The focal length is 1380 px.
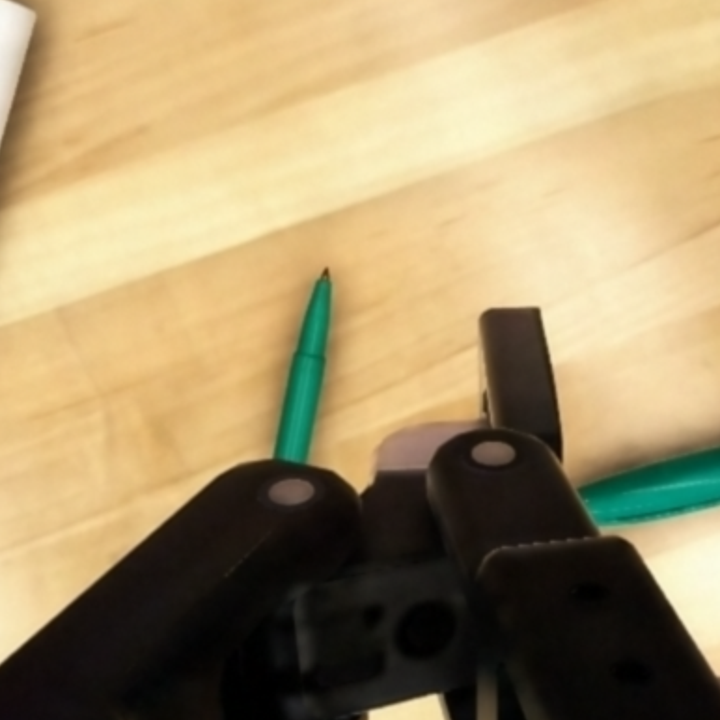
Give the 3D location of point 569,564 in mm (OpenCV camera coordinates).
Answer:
(15, 15, 100)

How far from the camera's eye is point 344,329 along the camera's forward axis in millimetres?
333

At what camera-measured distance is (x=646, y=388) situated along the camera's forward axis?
332 mm

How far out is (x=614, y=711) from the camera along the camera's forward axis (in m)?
0.085

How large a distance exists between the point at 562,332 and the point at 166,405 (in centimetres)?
9.7

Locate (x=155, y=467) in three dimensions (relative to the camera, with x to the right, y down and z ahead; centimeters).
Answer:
(-4.9, 2.6, 33.6)

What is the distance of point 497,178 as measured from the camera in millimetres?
331

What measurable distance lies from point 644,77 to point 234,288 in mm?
111

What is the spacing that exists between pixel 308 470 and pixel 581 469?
0.219m

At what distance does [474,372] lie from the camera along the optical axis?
33.3cm

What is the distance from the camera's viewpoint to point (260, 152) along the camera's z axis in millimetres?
331

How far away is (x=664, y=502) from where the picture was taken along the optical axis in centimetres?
32.1

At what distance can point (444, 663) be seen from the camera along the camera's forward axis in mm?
126

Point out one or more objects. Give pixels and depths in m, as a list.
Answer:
- green writing utensil (297, 387): 0.325 m

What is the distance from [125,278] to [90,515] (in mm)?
58
